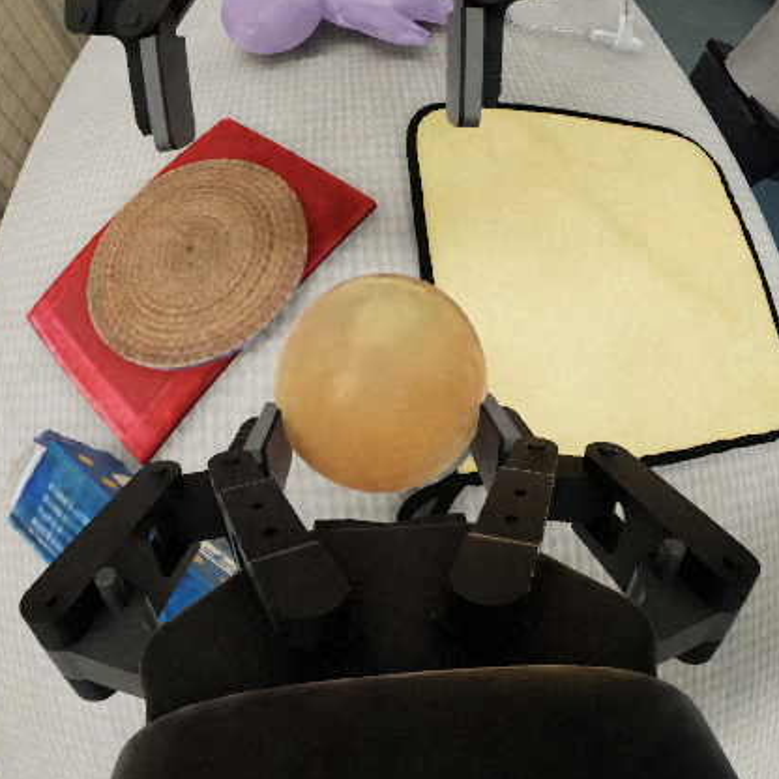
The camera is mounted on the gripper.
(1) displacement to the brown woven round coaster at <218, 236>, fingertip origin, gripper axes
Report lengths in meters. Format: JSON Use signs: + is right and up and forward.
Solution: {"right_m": -0.098, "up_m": 0.062, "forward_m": 0.147}
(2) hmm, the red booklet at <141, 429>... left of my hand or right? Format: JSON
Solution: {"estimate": "left"}
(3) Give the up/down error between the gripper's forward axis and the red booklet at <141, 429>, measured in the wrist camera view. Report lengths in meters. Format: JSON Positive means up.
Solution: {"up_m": -0.041}
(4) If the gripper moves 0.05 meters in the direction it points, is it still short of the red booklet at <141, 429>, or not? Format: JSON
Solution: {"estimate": true}
